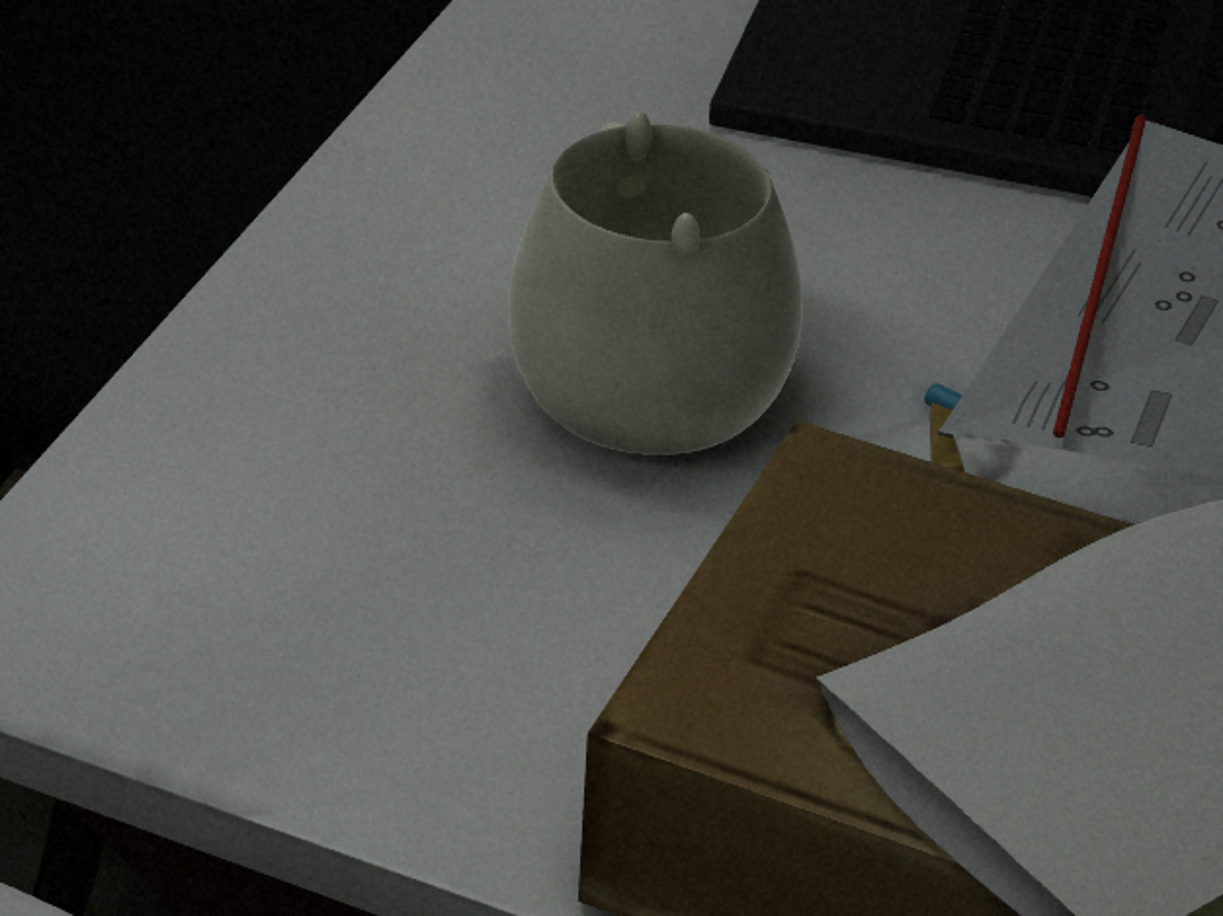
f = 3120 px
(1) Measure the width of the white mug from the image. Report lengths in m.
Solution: 0.12
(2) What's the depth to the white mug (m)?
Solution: 1.20
